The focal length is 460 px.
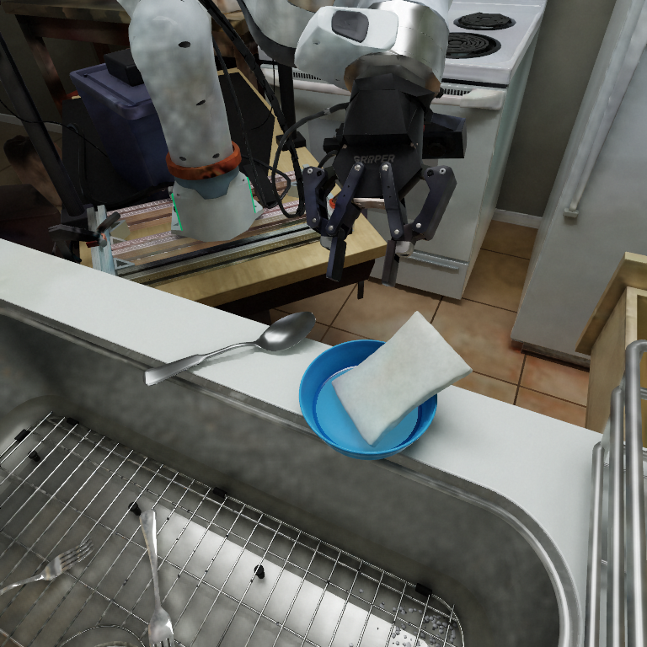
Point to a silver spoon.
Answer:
(297, 328)

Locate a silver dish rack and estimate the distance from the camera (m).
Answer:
[637, 552], 0.216 m

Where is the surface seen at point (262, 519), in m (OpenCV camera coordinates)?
(-0.079, 0.253, 0.588)

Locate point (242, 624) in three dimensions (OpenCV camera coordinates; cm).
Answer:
(-9.3, 34.3, 51.8)

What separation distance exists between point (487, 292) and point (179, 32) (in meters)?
1.552

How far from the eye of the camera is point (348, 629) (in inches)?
19.91

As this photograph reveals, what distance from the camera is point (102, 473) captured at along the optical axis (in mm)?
648

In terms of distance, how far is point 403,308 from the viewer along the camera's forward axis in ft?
5.950

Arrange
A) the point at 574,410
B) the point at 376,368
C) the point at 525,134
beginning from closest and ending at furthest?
the point at 376,368 → the point at 574,410 → the point at 525,134

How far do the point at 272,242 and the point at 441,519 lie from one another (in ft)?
2.054

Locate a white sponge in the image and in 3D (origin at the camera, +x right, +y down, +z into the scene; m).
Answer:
(378,385), at (0.047, 0.053, 0.391)

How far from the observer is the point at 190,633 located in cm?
51.6

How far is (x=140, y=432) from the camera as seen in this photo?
64.2cm

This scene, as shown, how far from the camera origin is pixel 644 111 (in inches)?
39.13

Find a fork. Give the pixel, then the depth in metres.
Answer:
(158, 626), 0.484 metres

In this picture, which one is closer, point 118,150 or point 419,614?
point 419,614

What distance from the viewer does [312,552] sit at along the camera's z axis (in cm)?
55.9

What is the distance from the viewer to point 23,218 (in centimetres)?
186.2

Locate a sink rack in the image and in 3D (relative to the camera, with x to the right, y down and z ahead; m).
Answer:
(132,507), at (-0.248, 0.239, 0.592)

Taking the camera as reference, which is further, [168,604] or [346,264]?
[346,264]

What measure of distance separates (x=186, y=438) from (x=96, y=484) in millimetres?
176

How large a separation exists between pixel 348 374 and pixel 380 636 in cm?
31.1
